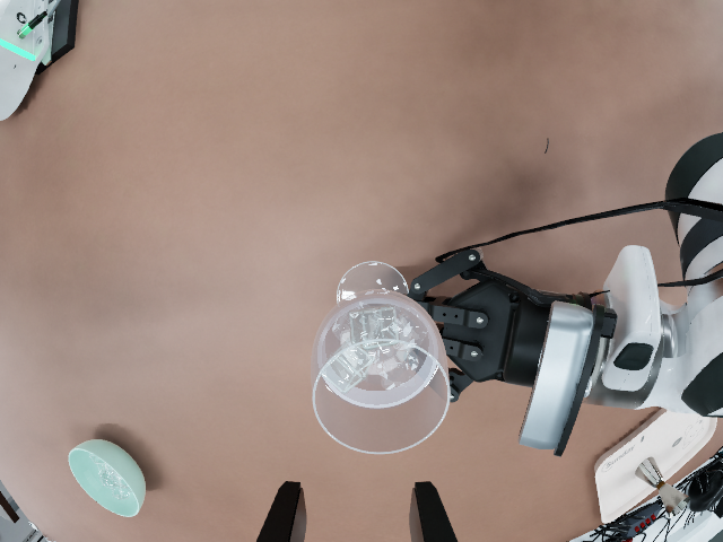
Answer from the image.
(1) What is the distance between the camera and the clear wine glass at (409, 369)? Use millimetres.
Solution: Approx. 201 mm
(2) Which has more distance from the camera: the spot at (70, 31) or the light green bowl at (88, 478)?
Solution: The light green bowl at (88, 478)
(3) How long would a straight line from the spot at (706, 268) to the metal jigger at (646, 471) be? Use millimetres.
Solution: Approx. 510 mm
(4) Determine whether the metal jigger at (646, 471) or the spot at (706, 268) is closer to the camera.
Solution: The spot at (706, 268)
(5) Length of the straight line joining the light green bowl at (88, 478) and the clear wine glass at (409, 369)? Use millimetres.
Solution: Approx. 562 mm
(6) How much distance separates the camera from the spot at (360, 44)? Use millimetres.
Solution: Approx. 297 mm
